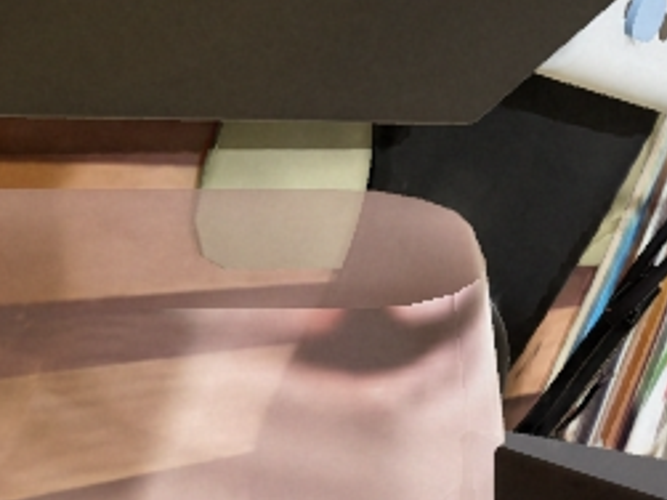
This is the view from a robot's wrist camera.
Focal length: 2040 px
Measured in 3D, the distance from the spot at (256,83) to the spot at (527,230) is 19.5 centimetres.
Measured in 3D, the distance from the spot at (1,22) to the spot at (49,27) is 1.0 centimetres.
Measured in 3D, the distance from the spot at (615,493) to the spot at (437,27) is 27.6 centimetres.
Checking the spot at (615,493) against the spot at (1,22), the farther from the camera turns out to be the spot at (1,22).
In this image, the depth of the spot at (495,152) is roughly 46.3 centimetres.
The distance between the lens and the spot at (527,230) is 49.9 centimetres.
